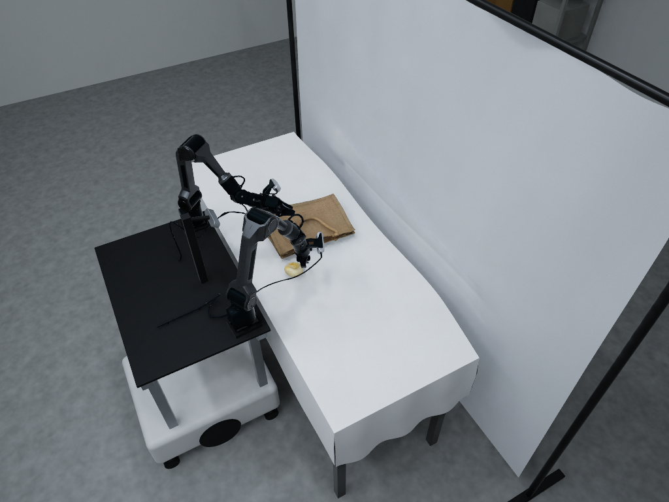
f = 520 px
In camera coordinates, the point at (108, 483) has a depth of 2.34 metres.
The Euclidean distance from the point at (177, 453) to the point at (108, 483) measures 0.34 metres.
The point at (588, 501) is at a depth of 2.27 metres.
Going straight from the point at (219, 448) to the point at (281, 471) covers 0.31 metres.
